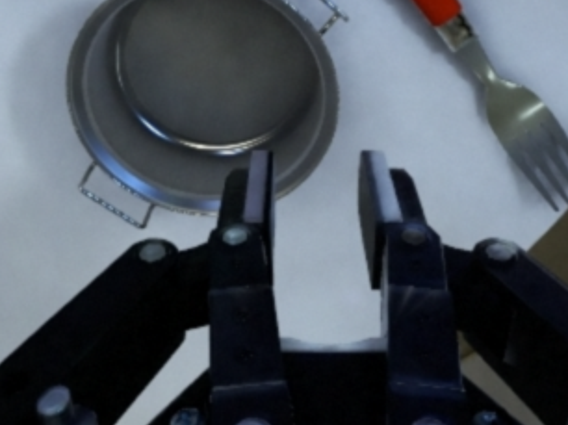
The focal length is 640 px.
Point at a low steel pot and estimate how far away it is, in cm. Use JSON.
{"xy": [158, 56], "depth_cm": 27.3}
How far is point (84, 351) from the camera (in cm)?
11.7
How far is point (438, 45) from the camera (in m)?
0.271
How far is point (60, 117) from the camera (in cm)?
28.8
